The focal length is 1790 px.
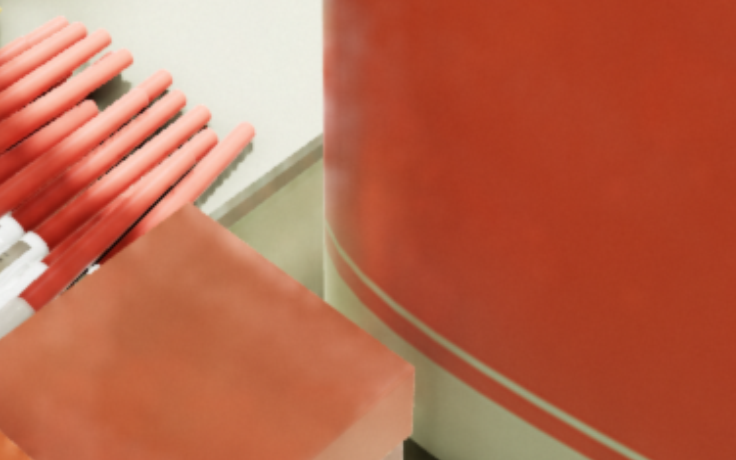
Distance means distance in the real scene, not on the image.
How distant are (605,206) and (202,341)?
87mm

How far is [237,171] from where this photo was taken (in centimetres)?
65.6

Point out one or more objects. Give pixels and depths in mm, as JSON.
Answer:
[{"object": "red pen", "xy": [92, 167], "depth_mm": 644}]

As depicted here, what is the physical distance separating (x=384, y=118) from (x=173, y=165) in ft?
0.931

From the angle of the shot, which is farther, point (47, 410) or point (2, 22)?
point (2, 22)

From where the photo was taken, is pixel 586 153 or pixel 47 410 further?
pixel 47 410

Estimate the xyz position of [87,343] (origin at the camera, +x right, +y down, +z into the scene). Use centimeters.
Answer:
(-5.6, 2.3, 35.9)

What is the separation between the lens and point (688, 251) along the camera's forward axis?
12.68 inches

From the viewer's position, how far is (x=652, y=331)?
0.342 meters

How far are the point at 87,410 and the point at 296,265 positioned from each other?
124 mm

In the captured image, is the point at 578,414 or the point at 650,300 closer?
the point at 650,300

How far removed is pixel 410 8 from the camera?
1.089 ft

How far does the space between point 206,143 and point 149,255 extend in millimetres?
282

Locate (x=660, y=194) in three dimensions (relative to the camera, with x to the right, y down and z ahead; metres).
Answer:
(0.051, -0.006, 0.317)

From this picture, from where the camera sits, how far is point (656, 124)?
307 mm

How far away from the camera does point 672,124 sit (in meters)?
0.305

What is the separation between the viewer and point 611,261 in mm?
337

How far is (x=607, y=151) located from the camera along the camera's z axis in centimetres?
31.9
